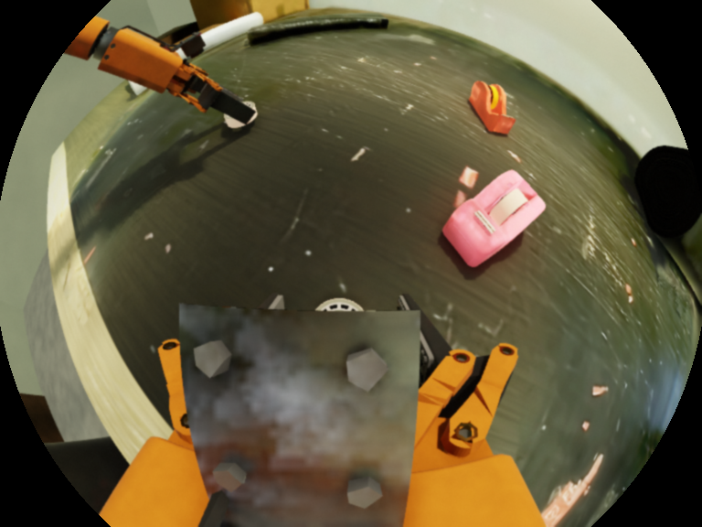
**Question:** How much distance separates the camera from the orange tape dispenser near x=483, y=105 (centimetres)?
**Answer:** 27.3

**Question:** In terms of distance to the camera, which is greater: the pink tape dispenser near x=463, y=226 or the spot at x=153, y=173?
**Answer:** spot at x=153, y=173

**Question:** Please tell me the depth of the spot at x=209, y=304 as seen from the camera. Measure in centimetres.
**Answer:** 18.9

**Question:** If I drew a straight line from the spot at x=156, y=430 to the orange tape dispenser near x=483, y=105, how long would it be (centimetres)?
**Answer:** 56.0

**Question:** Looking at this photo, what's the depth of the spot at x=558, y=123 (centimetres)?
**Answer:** 32.1

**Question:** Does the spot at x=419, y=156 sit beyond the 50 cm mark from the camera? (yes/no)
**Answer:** No.

